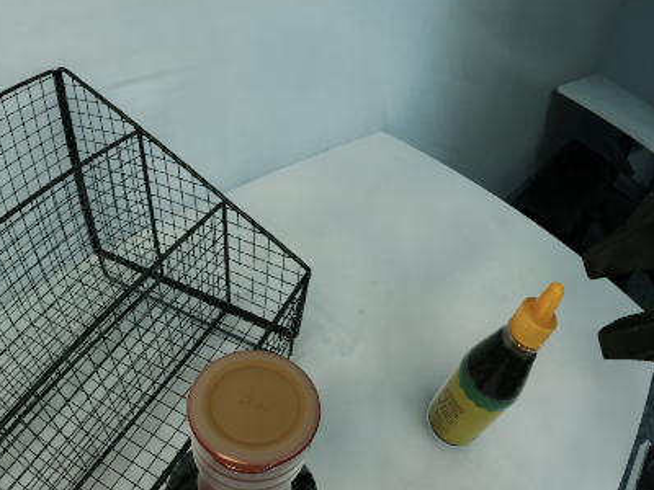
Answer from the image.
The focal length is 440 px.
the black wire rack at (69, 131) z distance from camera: 0.322 m
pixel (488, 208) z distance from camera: 0.681 m
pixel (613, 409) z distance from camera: 0.425 m
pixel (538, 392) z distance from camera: 0.421 m
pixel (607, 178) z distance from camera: 1.407 m
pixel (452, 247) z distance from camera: 0.578 m
